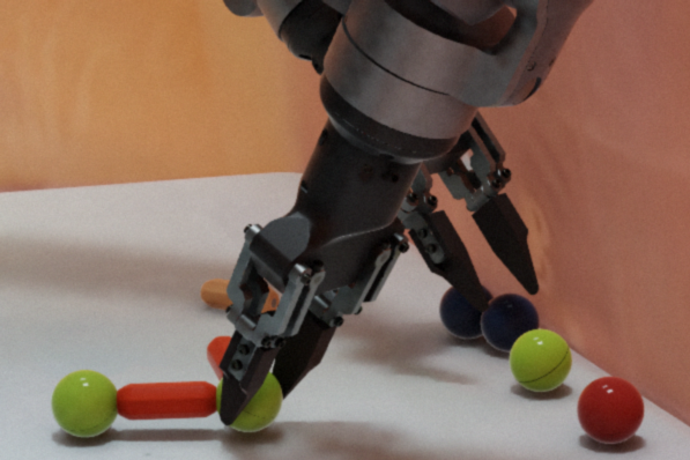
Operator: Can u tell how long the red stick at column 164, row 401 is
Report lengths in cm. No need to be exact. Reply in plain English.
Robot: The true length of the red stick at column 164, row 401, not its pixel size, is 5 cm.
Operator: How wide is the green ball at column 538, row 350 from the gripper's point of view (cm)? No need to be exact. Reply in plain English.
Robot: The green ball at column 538, row 350 has a width of 3 cm.
Operator: Measure how far the green ball at column 538, row 350 and the red ball at column 599, row 417 are from each other. Report lengths in cm. No need to be exact. Reply in plain English.
Robot: The segment joining the green ball at column 538, row 350 and the red ball at column 599, row 417 has a length of 9 cm.
Operator: With the gripper opened to 5 cm, will the red ball at column 599, row 417 fit between the fingers?
Robot: yes
